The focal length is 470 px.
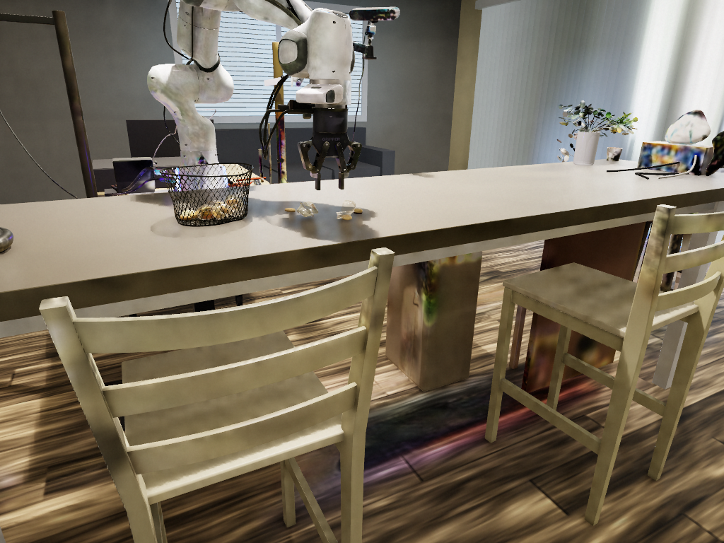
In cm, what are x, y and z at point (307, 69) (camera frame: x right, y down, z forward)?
(-11.1, -41.6, 96.7)

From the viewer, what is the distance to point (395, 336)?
2.12 m

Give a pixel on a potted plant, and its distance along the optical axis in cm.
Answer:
(614, 130), 180.2 cm

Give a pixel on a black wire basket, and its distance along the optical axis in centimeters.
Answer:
(225, 220), 98.8 centimeters

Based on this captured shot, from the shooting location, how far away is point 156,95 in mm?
1365

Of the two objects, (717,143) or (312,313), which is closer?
(312,313)

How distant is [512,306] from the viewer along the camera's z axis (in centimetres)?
151.4

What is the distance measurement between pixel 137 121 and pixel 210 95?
0.76 meters

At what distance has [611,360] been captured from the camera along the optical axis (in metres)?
2.22

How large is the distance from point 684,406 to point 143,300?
6.833 ft

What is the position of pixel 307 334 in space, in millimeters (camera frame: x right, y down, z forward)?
(-282, 330, 2449)

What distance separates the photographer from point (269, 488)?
1.49 m

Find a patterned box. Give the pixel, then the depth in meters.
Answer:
[662,155], 1.801 meters

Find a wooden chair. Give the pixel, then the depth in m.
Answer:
[172, 402], 0.605 m

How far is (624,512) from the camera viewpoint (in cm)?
142.1

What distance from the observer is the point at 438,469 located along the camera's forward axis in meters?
1.58

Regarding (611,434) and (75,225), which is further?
(611,434)

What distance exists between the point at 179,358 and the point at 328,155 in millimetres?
555

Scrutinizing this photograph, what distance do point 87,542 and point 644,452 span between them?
180.3 centimetres

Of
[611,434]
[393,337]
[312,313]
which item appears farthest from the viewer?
[393,337]

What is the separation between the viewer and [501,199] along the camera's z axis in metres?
1.27
